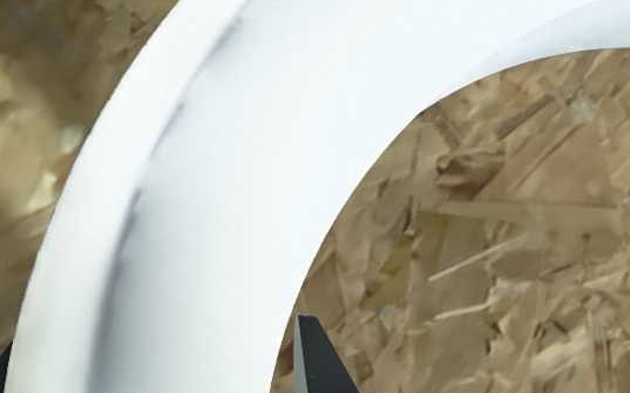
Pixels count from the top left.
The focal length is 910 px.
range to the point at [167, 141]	6.6 cm.
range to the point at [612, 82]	20.6 cm.
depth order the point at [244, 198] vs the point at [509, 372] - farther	The point at [509, 372].
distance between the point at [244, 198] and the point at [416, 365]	13.8 cm.
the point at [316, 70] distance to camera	6.7 cm.
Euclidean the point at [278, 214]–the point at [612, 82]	15.8 cm.
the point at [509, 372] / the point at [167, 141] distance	14.9 cm.
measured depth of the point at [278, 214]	6.6 cm.
